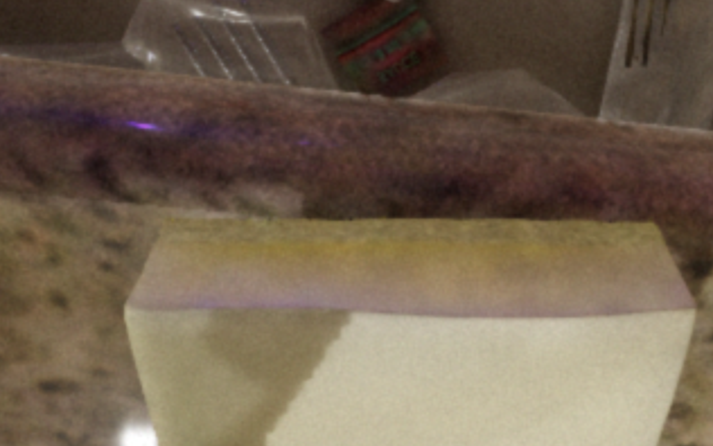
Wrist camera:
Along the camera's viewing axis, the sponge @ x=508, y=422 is 11.0 cm out.
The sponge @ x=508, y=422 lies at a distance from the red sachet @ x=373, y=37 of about 17.9 cm.
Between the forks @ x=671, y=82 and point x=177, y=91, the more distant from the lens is the forks @ x=671, y=82.
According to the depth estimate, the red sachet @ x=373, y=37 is 26.6 cm from the camera.
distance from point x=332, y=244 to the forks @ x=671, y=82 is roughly 19.7 cm
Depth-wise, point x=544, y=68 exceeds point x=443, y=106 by 10.3 cm.
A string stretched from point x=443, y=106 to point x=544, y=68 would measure 11.6 cm.
